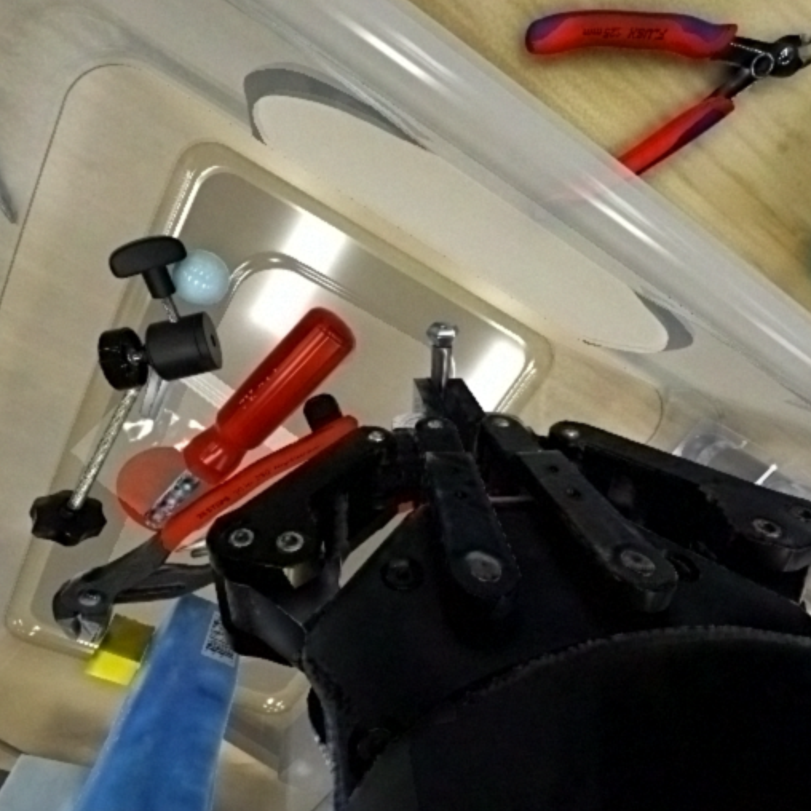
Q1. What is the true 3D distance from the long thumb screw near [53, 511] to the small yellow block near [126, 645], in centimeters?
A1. Roughly 11 cm.

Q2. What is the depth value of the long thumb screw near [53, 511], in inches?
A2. Maybe 9 in.

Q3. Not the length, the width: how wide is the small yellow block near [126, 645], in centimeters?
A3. It's about 3 cm across.

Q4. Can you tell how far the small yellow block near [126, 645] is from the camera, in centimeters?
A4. Somewhere near 27 cm.

